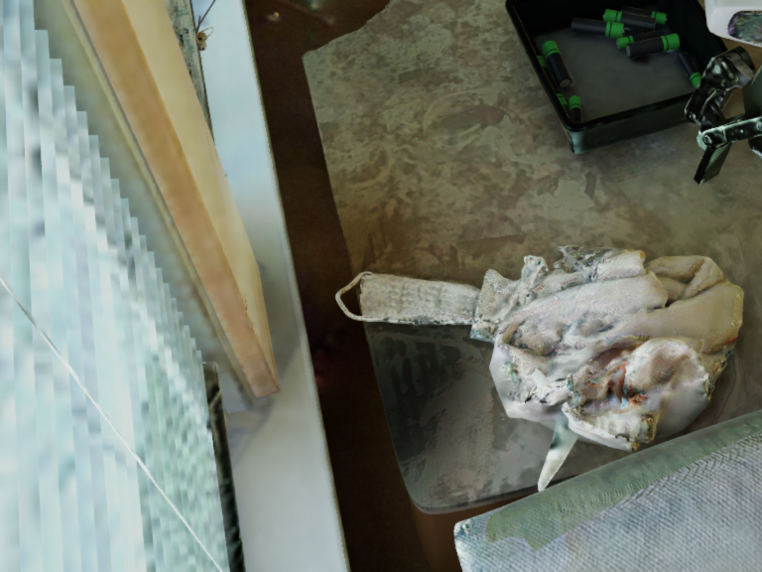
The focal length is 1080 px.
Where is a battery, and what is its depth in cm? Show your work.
Pixel: (644, 20)
Edge pixels: (603, 16), (654, 25)
Apparent size = √((654 − 603)² + (25 − 16)²) = 52 px
Actual size ≈ 5.0 cm
Distance = focal length × actual size / apparent size = 1080 × 5.0 / 52 = 103.8 cm
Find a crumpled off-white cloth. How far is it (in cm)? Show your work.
Pixel: (590, 344)
Edge pixels: (534, 256), (561, 465)
Apparent size = √((561 − 534)² + (465 − 256)²) = 211 px
Actual size ≈ 16.5 cm
Distance = focal length × actual size / apparent size = 1080 × 16.5 / 211 = 84.5 cm
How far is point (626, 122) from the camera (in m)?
0.944
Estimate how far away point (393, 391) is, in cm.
85.2
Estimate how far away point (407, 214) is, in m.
0.941
